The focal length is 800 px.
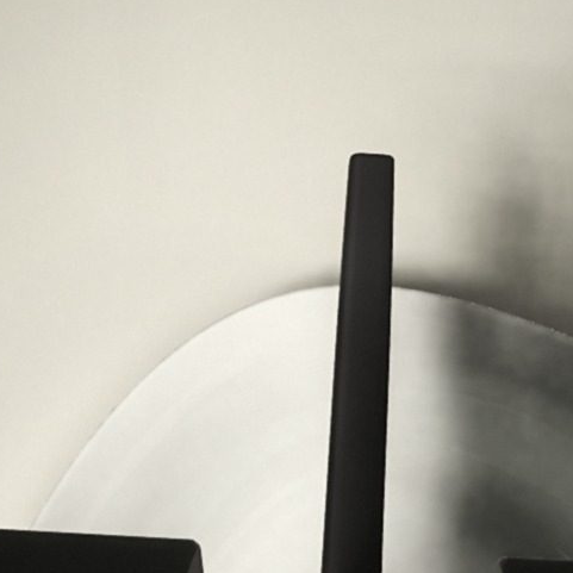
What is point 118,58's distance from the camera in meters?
0.290

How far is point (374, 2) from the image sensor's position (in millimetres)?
287

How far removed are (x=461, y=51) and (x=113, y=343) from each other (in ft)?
0.511

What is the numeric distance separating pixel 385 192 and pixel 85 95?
175 millimetres

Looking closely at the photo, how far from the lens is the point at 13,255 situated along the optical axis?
27.2 centimetres

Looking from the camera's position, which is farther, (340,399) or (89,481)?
(89,481)

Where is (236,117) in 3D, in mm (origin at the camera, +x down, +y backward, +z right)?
(-59, -279, -17)

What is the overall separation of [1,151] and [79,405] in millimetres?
94

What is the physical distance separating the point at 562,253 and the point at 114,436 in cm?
14.9

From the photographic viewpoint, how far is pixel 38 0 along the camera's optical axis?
0.983 feet

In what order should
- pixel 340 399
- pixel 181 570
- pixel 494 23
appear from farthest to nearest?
1. pixel 494 23
2. pixel 340 399
3. pixel 181 570

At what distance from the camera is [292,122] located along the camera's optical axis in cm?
27.7

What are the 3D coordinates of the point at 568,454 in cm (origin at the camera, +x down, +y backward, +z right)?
(4.6, -21.5, 7.7)

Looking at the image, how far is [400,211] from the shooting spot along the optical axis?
26.4cm

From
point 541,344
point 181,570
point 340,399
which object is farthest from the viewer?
point 541,344

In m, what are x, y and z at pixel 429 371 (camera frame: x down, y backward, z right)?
(0.023, -0.218, 0.039)

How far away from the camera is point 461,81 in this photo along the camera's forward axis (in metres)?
0.275

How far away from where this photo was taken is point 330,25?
0.939ft

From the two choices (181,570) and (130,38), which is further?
(130,38)

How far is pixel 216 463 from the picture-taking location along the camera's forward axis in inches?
8.87

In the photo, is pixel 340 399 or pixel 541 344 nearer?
pixel 340 399

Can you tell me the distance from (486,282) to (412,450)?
0.060m

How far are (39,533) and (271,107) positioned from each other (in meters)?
0.239
